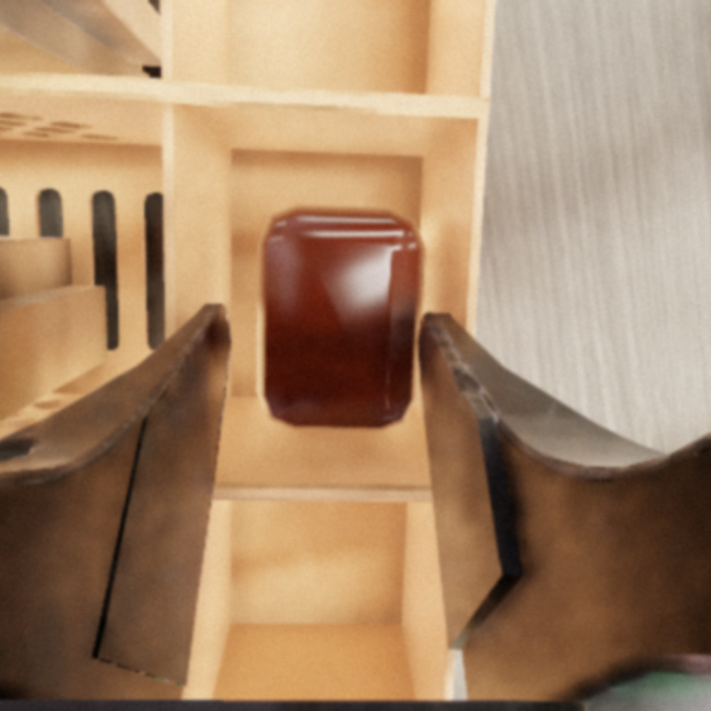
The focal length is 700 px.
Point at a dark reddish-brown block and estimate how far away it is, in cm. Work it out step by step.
Location: (363, 341)
Opposite edges: (335, 429), (343, 205)
Size in pixels = √((343 − 335)² + (429 − 205)²) = 224 px
True size ≈ 5.0 cm
Distance from the camera = focal length × true size ÷ size in pixels = 700 × 5.0 ÷ 224 = 15.6 cm
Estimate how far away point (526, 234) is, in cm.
23.1
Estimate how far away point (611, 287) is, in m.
0.236
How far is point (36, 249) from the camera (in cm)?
19.0
